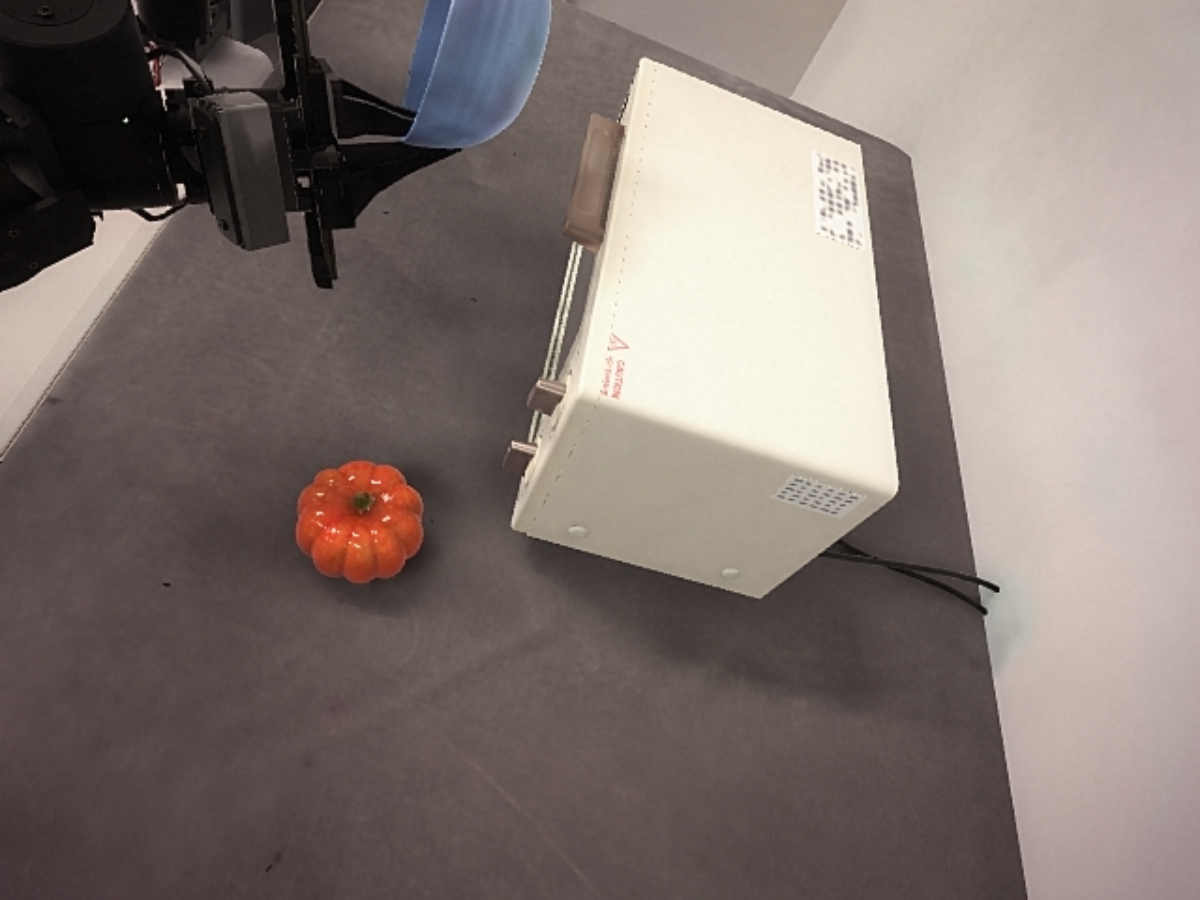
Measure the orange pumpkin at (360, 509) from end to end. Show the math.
Real size ≈ 8.1 cm
Endpoints: (360, 461), (360, 583)
Size in the image = 583 − 461 = 122 px
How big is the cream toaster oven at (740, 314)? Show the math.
Real size ≈ 38.5 cm
Endpoints: (675, 575), (790, 116)
Size in the image = √((790 − 675)² + (575 − 116)²) = 473 px
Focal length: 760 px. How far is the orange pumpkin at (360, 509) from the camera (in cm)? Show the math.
Distance from the camera = focal length × real size ÷ size in the image = 760 × 8.1 ÷ 122 = 50.5 cm
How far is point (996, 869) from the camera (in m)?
0.570
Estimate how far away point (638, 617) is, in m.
0.582
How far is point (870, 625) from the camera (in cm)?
64.9
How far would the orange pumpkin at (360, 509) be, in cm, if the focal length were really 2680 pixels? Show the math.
Distance from the camera = focal length × real size ÷ size in the image = 2680 × 8.1 ÷ 122 = 177.9 cm
